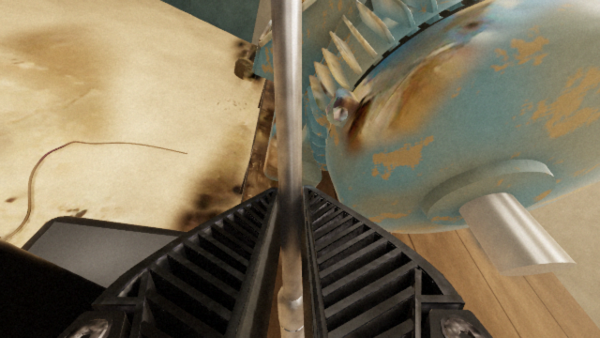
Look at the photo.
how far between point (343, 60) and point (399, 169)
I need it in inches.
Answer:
approximately 5.4 in
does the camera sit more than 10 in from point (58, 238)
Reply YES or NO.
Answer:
YES
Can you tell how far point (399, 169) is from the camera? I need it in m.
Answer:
approximately 0.147 m
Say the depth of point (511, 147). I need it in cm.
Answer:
approximately 12.4 cm
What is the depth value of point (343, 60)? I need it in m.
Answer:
approximately 0.200 m
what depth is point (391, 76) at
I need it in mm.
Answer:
approximately 132 mm
